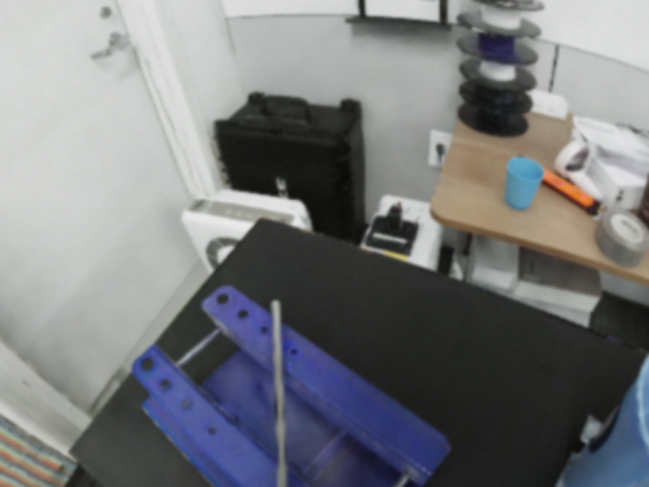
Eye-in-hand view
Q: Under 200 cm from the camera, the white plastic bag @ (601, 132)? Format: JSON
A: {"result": true}
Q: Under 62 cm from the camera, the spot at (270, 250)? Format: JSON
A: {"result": true}
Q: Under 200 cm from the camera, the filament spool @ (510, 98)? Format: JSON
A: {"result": true}
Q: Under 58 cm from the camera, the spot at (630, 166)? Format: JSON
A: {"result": false}
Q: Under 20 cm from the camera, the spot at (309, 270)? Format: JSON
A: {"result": false}
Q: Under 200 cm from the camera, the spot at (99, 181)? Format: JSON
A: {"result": true}
